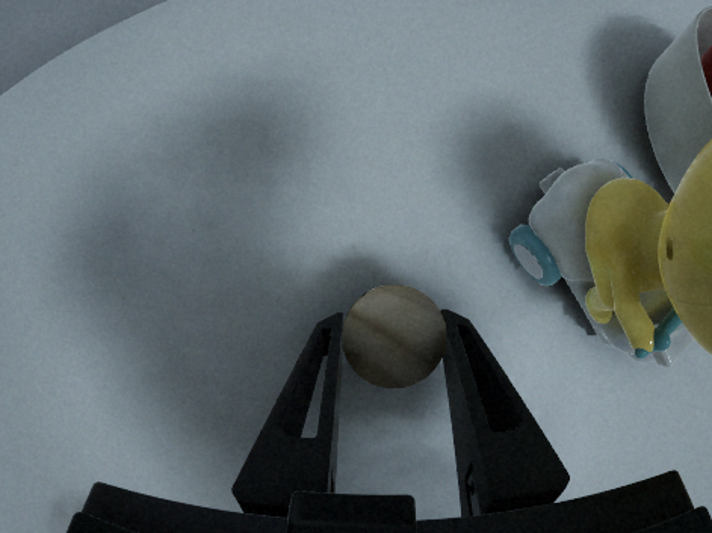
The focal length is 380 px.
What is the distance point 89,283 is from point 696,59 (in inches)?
11.17

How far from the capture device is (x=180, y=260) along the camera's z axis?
15.2cm

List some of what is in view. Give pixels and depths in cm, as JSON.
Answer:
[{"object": "yellow duck toy", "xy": [585, 228], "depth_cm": 10.6}, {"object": "small wooden disc", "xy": [410, 323], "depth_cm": 11.0}]

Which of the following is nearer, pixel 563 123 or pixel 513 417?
pixel 513 417

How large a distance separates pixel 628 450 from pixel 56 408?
0.985 feet

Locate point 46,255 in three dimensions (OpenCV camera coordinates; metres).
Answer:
(-0.168, -0.007, 0.158)

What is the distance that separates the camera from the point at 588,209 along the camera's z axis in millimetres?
105

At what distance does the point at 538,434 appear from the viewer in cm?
6.8

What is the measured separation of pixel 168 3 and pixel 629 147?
0.255 metres

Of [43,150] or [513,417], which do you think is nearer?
[513,417]

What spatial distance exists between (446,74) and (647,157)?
0.108m

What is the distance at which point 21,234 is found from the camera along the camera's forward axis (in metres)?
0.160

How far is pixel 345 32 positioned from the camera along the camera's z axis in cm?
15.3

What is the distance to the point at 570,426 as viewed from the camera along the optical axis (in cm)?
13.9

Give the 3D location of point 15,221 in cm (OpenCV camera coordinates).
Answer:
(-20.2, -2.8, 16.1)

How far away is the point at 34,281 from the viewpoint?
0.518 feet

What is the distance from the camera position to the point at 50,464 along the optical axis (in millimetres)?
153
